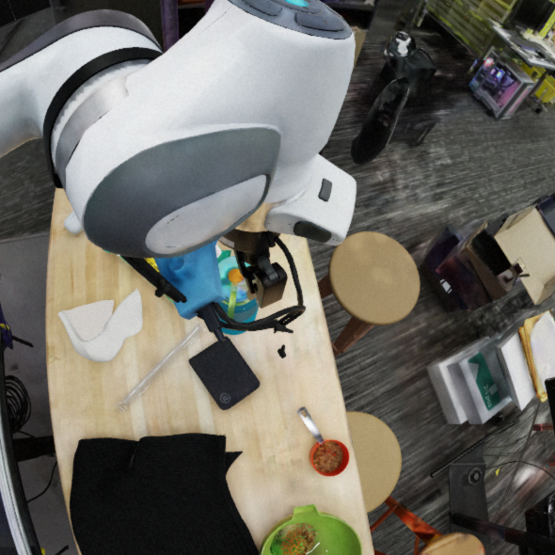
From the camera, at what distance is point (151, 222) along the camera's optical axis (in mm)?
146

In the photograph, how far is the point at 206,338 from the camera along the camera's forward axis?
68.4 cm

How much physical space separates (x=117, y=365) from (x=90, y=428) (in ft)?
0.465

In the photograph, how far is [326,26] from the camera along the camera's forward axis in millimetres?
132

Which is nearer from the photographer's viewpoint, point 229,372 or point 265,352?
point 229,372

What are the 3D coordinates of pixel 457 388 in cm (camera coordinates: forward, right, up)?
(154.7, 89.8, -55.3)

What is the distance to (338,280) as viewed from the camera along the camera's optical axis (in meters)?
1.123

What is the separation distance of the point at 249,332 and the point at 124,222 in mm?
573

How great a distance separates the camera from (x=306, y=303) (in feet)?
2.427

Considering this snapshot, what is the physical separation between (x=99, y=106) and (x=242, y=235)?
18.3 centimetres

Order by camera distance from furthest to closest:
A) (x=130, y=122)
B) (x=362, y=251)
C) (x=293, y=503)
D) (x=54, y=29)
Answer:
(x=362, y=251) > (x=293, y=503) > (x=54, y=29) > (x=130, y=122)

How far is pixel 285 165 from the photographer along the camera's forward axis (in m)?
0.204

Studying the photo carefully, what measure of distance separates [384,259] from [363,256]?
3.05 inches

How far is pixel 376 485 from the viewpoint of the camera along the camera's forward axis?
904 millimetres

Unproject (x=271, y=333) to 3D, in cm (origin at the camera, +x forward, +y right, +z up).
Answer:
(70.7, -1.2, -11.3)

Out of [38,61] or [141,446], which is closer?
[38,61]

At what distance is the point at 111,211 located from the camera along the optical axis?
0.457 feet
